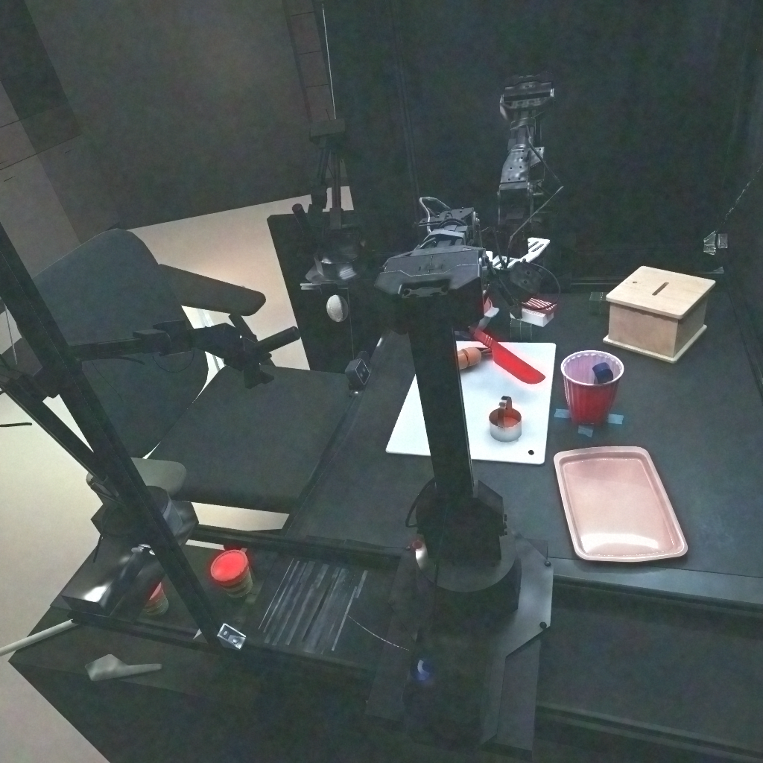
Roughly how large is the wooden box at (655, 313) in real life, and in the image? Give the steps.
Actual size ~ 20.0 cm
Edges: (610, 304), (704, 324)
Apparent size = sqrt((704 - 610)**2 + (324 - 304)**2) = 96 px
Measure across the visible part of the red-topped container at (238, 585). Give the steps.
Actual size ~ 6.0 cm
Edges: (222, 586), (248, 562)
Apparent size = sqrt((248 - 222)**2 + (586 - 562)**2) = 35 px
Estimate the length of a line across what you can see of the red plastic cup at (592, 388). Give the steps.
Actual size ~ 14.7 cm
Edges: (586, 435), (597, 351)
Apparent size = sqrt((597 - 586)**2 + (435 - 351)**2) = 85 px
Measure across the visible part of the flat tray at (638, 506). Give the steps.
Actual size ~ 15.4 cm
Edges: (565, 516), (666, 494)
Apparent size = sqrt((666 - 565)**2 + (516 - 494)**2) = 103 px
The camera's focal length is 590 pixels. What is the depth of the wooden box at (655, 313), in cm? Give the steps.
Distance from the camera = focal length * actual size / apparent size = 590 * 20.0 / 96 = 122.9 cm
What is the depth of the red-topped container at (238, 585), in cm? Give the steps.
Distance from the camera = focal length * actual size / apparent size = 590 * 6.0 / 35 = 101.1 cm
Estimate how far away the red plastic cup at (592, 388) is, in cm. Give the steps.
Distance from the camera = focal length * actual size / apparent size = 590 * 14.7 / 85 = 102.0 cm
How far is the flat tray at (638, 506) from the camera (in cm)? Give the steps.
Distance from the camera = focal length * actual size / apparent size = 590 * 15.4 / 103 = 88.2 cm
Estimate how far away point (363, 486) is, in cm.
101.4
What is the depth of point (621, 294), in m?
1.16
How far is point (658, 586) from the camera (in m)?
0.78
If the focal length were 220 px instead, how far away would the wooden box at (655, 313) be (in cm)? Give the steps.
Distance from the camera = focal length * actual size / apparent size = 220 * 20.0 / 96 = 45.8 cm
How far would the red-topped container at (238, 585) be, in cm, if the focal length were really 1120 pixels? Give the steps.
Distance from the camera = focal length * actual size / apparent size = 1120 * 6.0 / 35 = 192.0 cm
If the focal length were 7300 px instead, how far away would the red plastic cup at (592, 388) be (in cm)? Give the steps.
Distance from the camera = focal length * actual size / apparent size = 7300 * 14.7 / 85 = 1262.5 cm
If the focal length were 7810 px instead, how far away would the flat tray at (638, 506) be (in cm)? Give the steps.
Distance from the camera = focal length * actual size / apparent size = 7810 * 15.4 / 103 = 1167.7 cm
